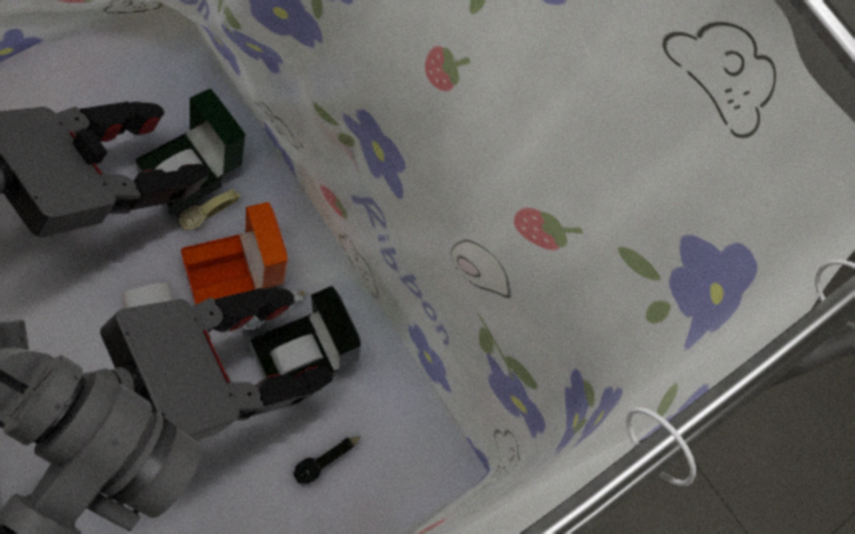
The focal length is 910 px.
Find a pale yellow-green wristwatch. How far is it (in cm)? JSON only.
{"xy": [193, 212], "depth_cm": 147.5}
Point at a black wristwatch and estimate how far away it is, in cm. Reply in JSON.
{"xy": [303, 469], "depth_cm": 136.7}
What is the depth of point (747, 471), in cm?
233.1
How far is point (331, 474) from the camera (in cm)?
139.1
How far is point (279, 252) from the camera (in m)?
1.352
